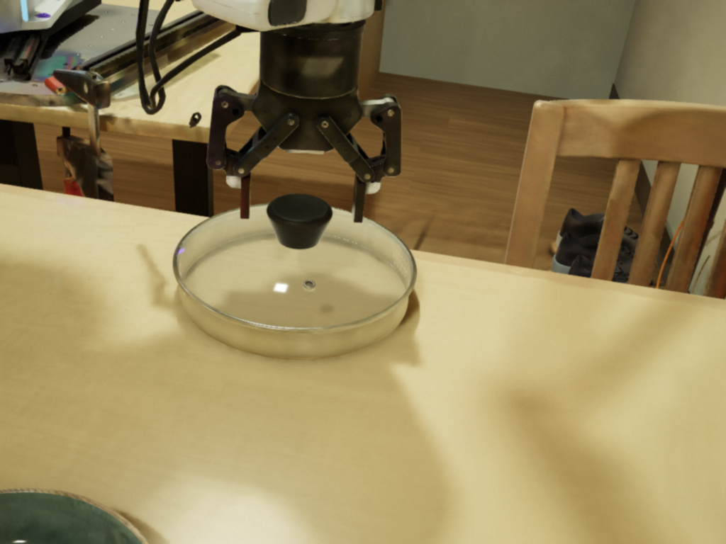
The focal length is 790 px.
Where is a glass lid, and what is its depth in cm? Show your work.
Pixel: (233, 273)
Endpoints: (183, 307), (410, 250)
Size in the image = sqrt((410 - 183)**2 + (307 - 250)**2) = 234 px
True size ~ 20.1 cm
Depth = focal length * true size / size in the image = 790 * 20.1 / 234 = 67.9 cm
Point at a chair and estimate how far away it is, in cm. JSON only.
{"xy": [622, 132], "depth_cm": 88.8}
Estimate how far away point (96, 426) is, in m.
0.530
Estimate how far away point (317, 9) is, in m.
0.515
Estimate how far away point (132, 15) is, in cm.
114.5
